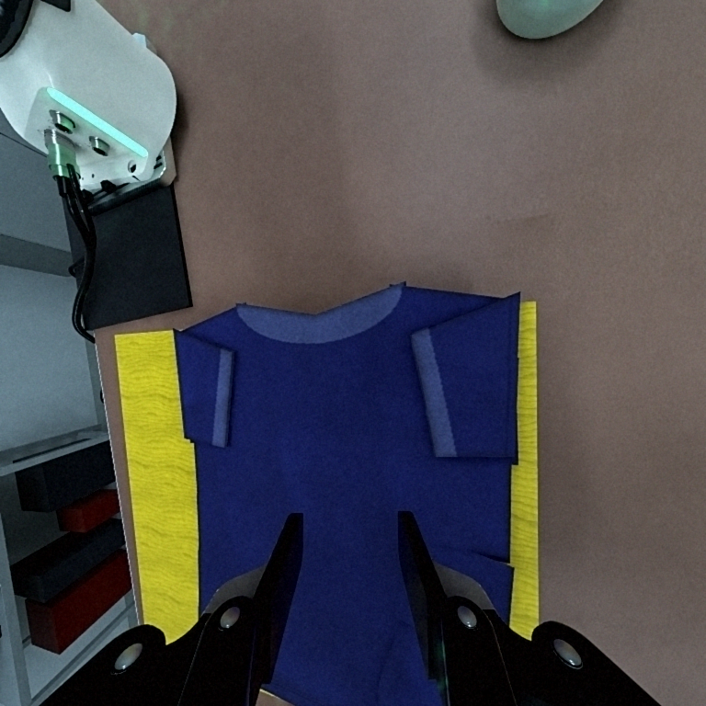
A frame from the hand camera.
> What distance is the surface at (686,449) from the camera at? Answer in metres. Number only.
0.194
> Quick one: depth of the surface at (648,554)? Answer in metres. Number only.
0.205
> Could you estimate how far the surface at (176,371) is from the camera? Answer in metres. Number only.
0.225
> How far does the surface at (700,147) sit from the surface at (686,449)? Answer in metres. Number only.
0.267
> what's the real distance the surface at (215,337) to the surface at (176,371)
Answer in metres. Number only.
0.068
